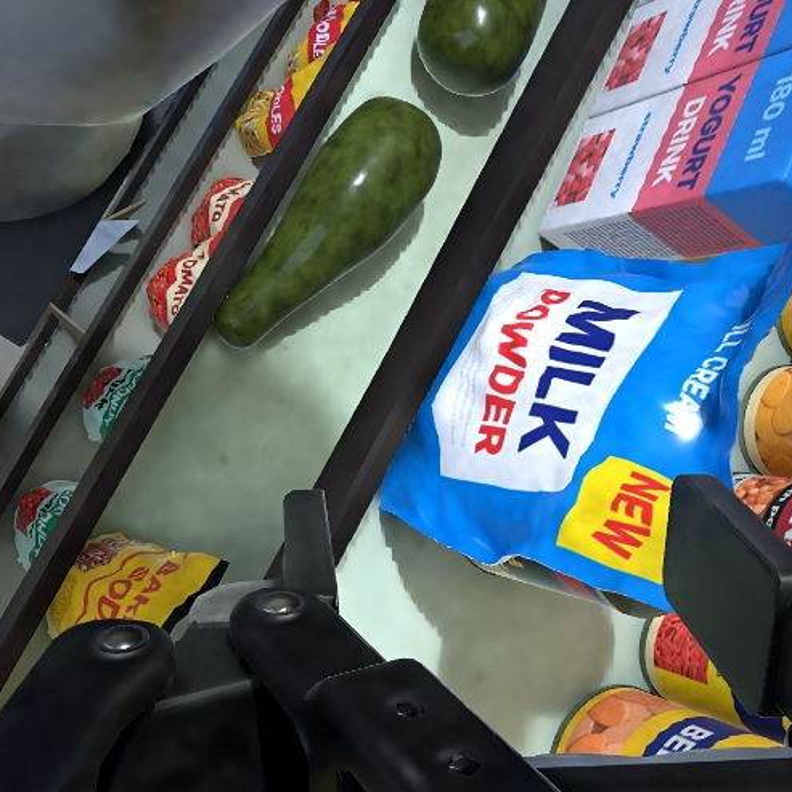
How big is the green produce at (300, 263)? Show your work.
Real size ≈ 18.7 cm
Edge pixels: (234, 348), (422, 109)
Size in pixels = √((422 − 234)² + (348 − 109)²) = 304 px
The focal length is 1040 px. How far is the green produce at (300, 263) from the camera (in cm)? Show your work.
Depth = focal length × real size ÷ size in pixels = 1040 × 18.7 ÷ 304 = 64.0 cm
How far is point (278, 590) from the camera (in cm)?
12.4
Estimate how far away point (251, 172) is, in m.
0.983
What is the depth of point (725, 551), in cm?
14.6
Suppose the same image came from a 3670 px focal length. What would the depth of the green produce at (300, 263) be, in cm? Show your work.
Depth = focal length × real size ÷ size in pixels = 3670 × 18.7 ÷ 304 = 225.8 cm
